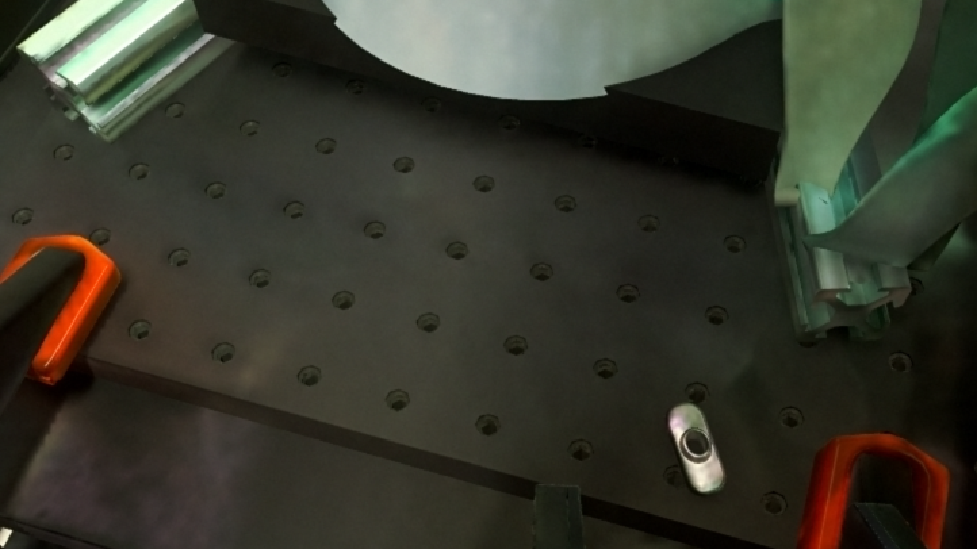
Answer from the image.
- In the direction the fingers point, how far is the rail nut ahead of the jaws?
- It's 10.2 cm.
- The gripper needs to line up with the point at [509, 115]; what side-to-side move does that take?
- For the point at [509, 115]: 3.5 cm to the left.
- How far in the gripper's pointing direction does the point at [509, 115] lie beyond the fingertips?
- The point at [509, 115] is 18.1 cm ahead.
